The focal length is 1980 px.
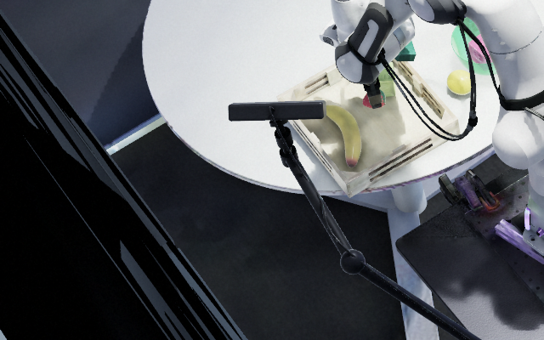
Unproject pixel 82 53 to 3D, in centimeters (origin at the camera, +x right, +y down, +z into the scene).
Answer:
(-48.5, -30.0, 506.7)

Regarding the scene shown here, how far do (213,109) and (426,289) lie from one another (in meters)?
0.818

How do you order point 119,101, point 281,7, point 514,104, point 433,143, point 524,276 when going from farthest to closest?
point 119,101, point 281,7, point 433,143, point 524,276, point 514,104

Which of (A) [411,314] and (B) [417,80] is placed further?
(A) [411,314]

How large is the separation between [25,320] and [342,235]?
69.8 centimetres

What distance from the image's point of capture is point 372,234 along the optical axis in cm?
503.7

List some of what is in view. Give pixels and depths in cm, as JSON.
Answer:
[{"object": "yellow banana", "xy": [353, 147], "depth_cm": 422.2}]

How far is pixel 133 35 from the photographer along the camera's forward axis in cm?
512.5

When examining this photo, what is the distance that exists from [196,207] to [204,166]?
0.137 m

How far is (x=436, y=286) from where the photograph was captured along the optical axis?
3973 millimetres

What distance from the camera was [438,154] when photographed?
4.214m

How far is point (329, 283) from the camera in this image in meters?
4.971

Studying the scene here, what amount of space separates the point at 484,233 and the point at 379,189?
286 millimetres

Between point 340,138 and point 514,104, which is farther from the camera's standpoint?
point 340,138

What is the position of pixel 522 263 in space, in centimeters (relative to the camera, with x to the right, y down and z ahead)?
(50.1, 18.8, 395.1)

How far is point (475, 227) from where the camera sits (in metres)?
4.027

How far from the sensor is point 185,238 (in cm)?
513.9

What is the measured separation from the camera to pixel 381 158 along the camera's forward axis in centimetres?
422.9
